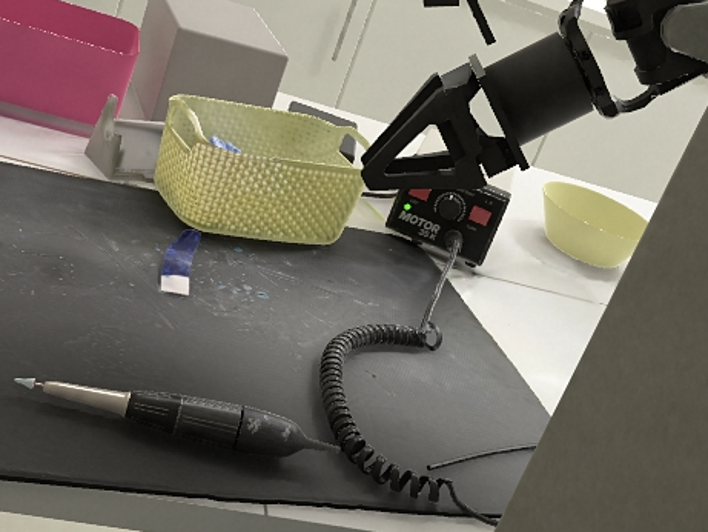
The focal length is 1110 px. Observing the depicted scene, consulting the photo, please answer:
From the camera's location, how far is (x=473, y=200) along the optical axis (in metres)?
1.052

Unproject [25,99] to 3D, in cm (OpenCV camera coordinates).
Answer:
(-30.1, -15.3, 104.0)

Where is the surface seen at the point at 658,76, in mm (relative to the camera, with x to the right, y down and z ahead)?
(194, -121, 700)

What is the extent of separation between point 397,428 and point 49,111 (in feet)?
1.617

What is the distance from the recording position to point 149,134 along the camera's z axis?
3.308 ft

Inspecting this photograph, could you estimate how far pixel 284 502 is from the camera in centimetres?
65.4

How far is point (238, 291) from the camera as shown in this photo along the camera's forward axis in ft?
2.845

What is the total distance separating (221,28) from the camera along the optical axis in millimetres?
1117

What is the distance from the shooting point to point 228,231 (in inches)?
36.94

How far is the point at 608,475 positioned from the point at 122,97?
28.56 inches

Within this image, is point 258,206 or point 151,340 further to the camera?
point 258,206

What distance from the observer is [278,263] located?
93.6cm

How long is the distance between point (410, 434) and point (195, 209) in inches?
11.09

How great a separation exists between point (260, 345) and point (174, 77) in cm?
38.8

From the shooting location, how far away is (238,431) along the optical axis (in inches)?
26.14

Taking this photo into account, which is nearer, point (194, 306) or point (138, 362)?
point (138, 362)

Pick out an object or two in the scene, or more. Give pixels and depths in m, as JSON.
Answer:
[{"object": "black rotary handpiece", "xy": [160, 414], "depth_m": 0.657}, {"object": "blue articulating paper strip", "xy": [188, 239], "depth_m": 0.904}, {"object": "grey tool stand", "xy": [143, 143], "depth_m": 1.009}, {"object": "yellow-green plastic basket", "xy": [217, 185], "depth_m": 0.909}, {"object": "black coiled cord", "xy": [383, 337], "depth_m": 0.858}, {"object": "pale yellow bowl", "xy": [575, 229], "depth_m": 1.192}]

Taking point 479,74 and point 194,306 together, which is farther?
point 194,306
